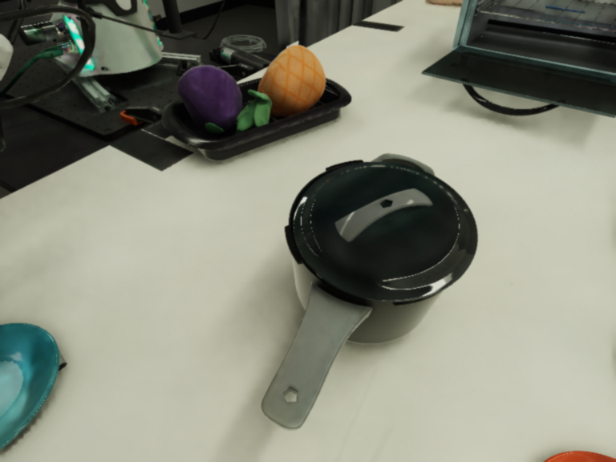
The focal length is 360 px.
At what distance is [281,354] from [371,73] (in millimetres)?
552

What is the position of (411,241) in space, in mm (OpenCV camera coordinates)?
(60, 6, 208)

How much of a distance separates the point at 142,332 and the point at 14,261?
0.158 m

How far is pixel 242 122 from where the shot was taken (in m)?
0.452

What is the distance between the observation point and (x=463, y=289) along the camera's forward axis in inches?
11.78

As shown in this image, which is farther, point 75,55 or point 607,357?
point 75,55

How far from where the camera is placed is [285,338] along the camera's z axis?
0.268 meters

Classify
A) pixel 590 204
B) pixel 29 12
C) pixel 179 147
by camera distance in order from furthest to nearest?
pixel 179 147, pixel 590 204, pixel 29 12

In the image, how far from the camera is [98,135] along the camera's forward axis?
56.2 cm

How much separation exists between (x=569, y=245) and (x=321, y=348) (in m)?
0.283

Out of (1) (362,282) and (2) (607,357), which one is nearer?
(1) (362,282)

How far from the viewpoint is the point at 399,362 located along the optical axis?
25.4 centimetres

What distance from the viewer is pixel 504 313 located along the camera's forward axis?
0.283 m

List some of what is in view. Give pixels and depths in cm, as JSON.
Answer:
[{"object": "lid", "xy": [406, 211], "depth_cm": 22.2}, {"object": "pineapple plush toy", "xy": [285, 92], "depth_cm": 46.8}, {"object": "purple plush toy", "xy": [202, 102], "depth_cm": 43.7}, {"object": "saucepan", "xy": [308, 347], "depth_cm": 18.8}]

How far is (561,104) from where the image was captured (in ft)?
1.466

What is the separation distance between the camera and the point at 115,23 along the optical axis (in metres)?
0.595

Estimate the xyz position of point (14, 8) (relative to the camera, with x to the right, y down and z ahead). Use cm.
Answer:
(-96.9, -73.6, 119.1)

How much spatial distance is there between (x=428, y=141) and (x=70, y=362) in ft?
1.461
